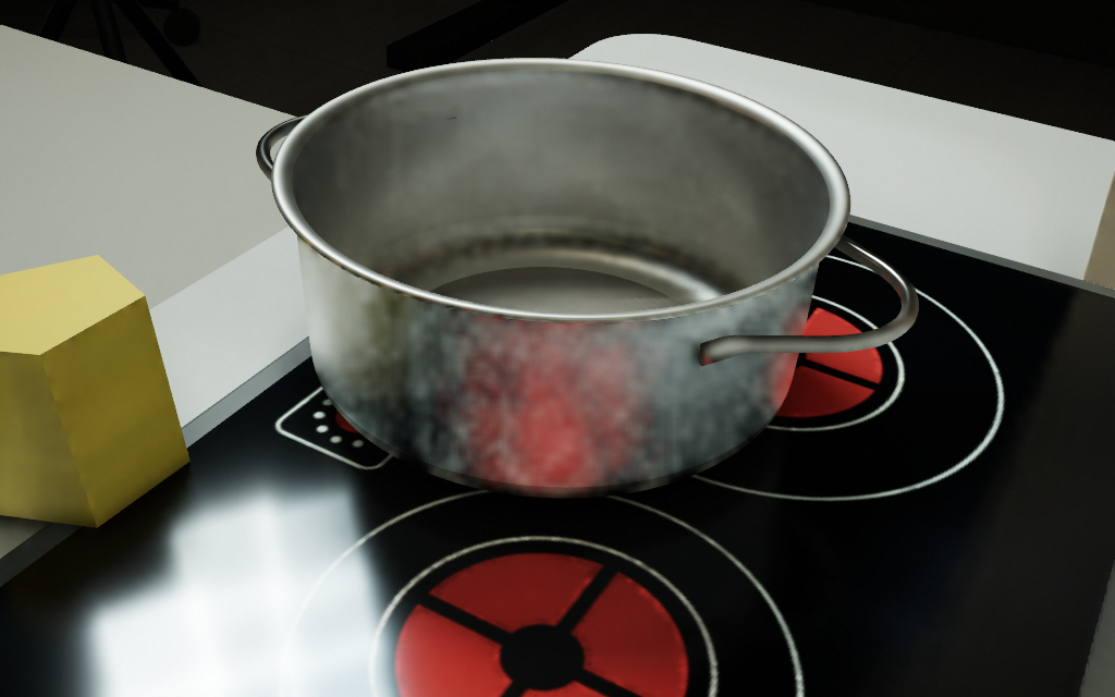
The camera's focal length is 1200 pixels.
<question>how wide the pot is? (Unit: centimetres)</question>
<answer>12 centimetres</answer>
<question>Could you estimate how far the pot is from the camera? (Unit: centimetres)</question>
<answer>31 centimetres</answer>
